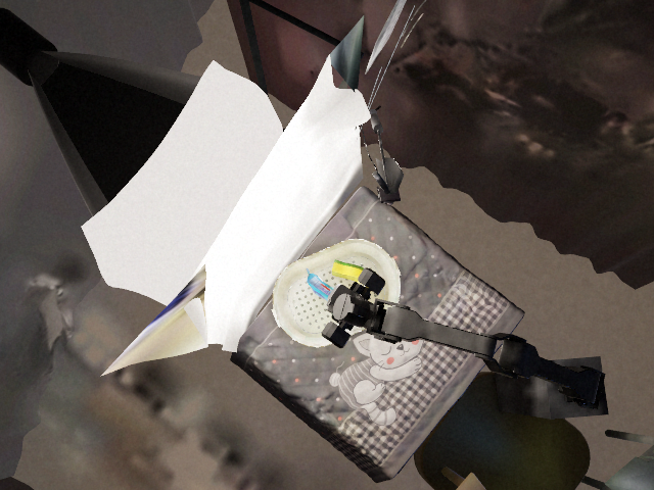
[request] How far do you reckon the yellow sponge at (x=353, y=270) is from pixel (x=330, y=360)? Use a full sentence.
[reply] The real-world distance between the yellow sponge at (x=353, y=270) and pixel (x=330, y=360) is approximately 0.23 m.
[request] How far do you reckon pixel (x=118, y=137) is from the blue package at (x=319, y=287)? Use a full sentence.
[reply] The real-world distance between pixel (x=118, y=137) and the blue package at (x=319, y=287) is approximately 0.56 m.
[request] How far do you reckon pixel (x=447, y=451) is from pixel (x=489, y=435)? Use a full sentence.
[reply] The real-world distance between pixel (x=447, y=451) and pixel (x=489, y=435) is approximately 0.14 m.
[request] How far do you reckon pixel (x=516, y=451) is from pixel (x=501, y=323)? Use a full sentence.
[reply] The real-world distance between pixel (x=516, y=451) and pixel (x=501, y=323) is approximately 0.70 m.
